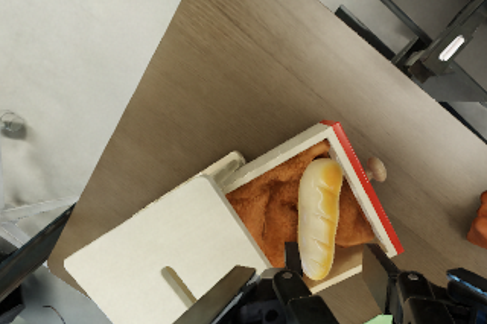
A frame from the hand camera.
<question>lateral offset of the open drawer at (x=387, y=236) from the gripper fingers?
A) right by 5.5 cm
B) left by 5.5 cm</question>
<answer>A</answer>
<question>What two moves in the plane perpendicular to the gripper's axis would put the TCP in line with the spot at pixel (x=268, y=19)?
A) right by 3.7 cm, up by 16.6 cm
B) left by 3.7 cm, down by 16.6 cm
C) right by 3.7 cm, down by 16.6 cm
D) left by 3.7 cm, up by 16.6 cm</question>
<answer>D</answer>
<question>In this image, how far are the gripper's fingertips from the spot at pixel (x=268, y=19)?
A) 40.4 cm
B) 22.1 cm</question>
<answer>B</answer>
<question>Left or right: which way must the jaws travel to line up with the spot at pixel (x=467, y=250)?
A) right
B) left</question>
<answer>A</answer>
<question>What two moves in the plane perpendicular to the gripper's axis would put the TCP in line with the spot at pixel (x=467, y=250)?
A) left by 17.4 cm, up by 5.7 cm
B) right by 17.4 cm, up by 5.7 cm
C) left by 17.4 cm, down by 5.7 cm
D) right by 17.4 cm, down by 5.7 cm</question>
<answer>D</answer>
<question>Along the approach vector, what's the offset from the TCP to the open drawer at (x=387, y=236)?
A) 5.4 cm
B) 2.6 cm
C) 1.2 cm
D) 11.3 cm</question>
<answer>A</answer>
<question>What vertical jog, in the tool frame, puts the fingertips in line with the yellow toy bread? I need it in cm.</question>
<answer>up by 0.5 cm</answer>
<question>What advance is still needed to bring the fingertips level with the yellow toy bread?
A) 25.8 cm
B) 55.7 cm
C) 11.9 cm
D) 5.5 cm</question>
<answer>D</answer>
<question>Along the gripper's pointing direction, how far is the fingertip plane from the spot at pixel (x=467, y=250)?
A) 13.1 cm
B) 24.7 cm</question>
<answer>A</answer>
